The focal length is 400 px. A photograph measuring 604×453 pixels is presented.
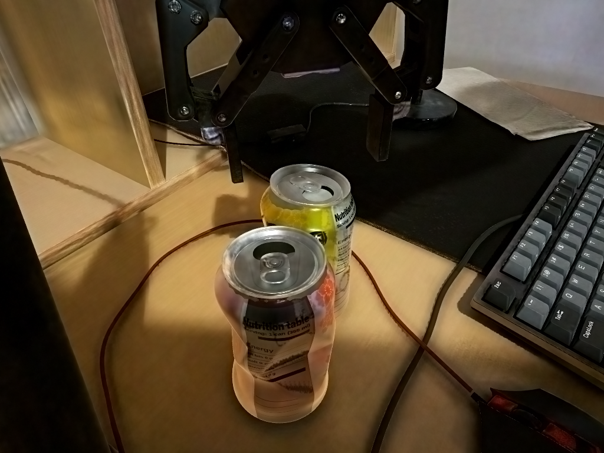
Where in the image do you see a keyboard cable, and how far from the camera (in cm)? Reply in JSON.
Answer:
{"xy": [441, 295], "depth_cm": 33.5}

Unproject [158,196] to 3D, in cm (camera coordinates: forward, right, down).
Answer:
(45.3, -16.2, -3.4)

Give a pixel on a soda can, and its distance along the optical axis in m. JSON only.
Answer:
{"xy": [260, 267], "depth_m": 0.203}

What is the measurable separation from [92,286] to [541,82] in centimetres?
110.7

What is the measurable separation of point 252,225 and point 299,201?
0.176 m

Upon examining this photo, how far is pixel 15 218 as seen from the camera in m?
0.151

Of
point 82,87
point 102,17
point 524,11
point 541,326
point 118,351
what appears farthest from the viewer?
point 524,11

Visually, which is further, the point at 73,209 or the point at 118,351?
the point at 73,209

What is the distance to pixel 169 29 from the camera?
0.179 metres

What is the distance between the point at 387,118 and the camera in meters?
0.238

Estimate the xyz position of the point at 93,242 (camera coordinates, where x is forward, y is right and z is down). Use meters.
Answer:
(0.402, -0.209, 0.016)

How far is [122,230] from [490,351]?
0.358 metres

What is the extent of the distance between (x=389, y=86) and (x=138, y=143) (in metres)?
0.283

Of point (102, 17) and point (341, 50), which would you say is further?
point (102, 17)

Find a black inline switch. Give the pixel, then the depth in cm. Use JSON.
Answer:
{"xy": [283, 134], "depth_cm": 52.4}

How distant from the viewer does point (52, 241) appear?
0.377 m

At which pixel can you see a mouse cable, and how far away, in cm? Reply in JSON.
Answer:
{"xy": [110, 413], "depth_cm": 24.8}

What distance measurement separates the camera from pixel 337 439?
25.3cm

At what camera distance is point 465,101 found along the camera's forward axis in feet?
2.118

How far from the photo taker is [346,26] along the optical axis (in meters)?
0.193

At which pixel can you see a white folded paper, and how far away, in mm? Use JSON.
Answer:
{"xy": [526, 107], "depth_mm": 624}

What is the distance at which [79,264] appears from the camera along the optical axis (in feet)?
1.240
